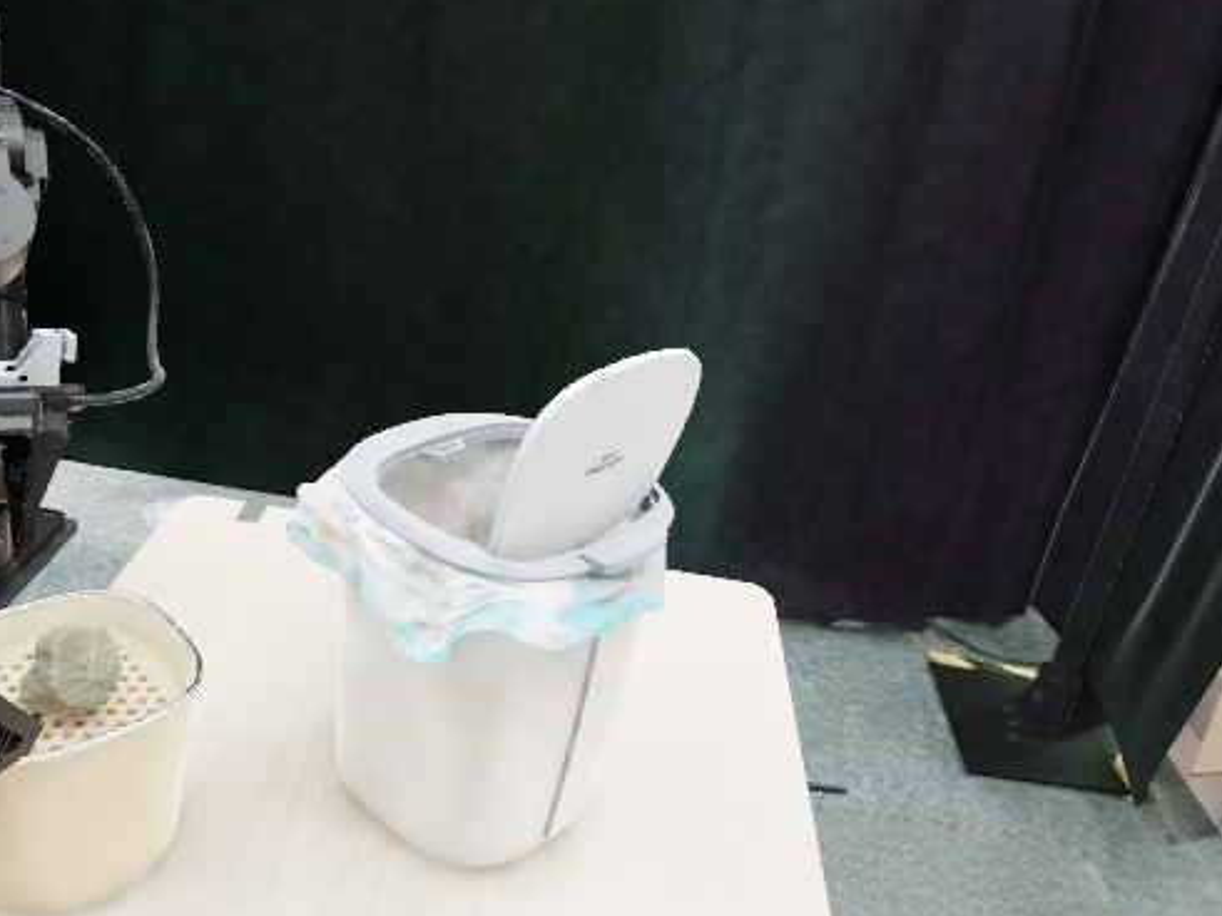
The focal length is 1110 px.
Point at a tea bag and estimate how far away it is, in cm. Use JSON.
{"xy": [63, 675], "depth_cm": 65.1}
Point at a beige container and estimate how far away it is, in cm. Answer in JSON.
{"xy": [53, 840], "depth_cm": 63.7}
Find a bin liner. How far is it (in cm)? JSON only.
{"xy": [374, 558], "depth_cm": 67.2}
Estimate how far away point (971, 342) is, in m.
2.051
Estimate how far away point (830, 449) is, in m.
2.086
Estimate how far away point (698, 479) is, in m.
2.132
